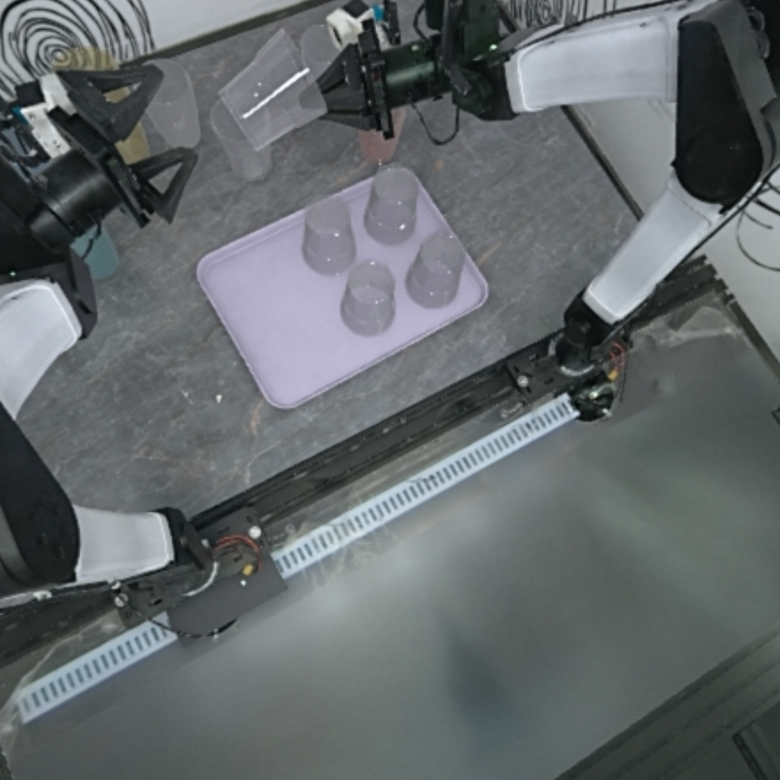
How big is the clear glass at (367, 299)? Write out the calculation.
Physical size ~ 11.2 cm
Edge pixels: (367, 258), (367, 336)
Apparent size = 336 - 258 = 78 px
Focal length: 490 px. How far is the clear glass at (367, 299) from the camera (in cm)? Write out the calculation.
Depth = focal length * physical size / apparent size = 490 * 11.2 / 78 = 70.4 cm
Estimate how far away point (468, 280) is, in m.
0.761
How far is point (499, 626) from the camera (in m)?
0.659
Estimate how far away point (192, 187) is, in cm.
75.8
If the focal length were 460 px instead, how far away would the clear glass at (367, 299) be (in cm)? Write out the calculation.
Depth = focal length * physical size / apparent size = 460 * 11.2 / 78 = 66.1 cm
